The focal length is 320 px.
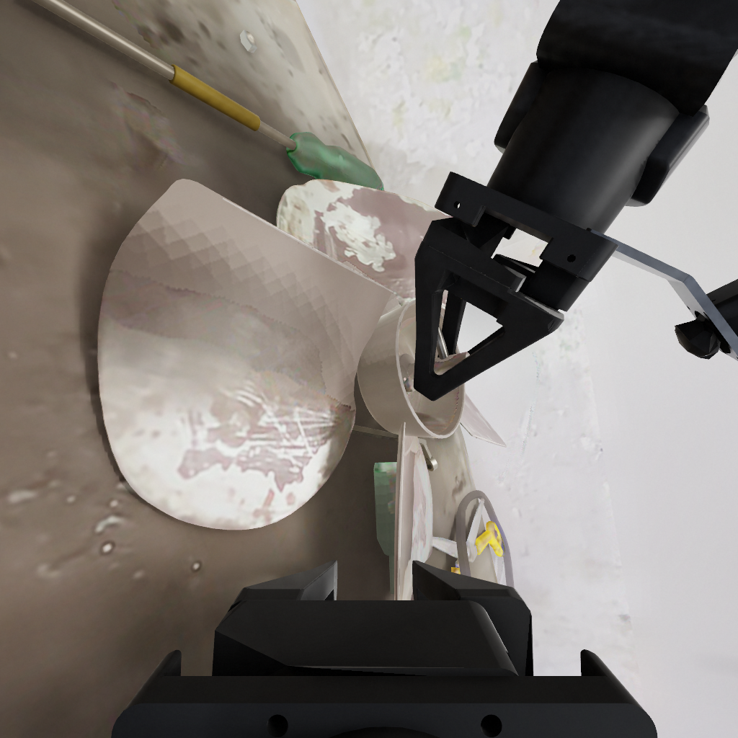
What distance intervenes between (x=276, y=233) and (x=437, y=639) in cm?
14.9

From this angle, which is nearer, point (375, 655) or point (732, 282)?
point (375, 655)

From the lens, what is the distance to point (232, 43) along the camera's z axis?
0.212 m

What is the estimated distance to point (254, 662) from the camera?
0.249ft

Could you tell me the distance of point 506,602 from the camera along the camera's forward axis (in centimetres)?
9.0

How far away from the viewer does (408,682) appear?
6.5 centimetres

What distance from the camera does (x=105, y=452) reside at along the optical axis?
0.114 metres

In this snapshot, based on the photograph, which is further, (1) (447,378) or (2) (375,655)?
(1) (447,378)

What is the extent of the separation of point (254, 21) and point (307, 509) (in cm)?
33.8

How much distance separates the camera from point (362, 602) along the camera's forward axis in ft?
0.288

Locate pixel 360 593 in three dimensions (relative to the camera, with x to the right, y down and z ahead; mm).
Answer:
(-5, 137, 198)

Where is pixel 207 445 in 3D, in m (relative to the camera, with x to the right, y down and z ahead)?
(-0.068, 0.032, 0.136)

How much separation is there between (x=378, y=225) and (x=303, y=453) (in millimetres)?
181

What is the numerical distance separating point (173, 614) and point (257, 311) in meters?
0.121

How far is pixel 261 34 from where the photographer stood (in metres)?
0.239

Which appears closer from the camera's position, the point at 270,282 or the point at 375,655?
the point at 375,655

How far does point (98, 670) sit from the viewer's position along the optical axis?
101mm
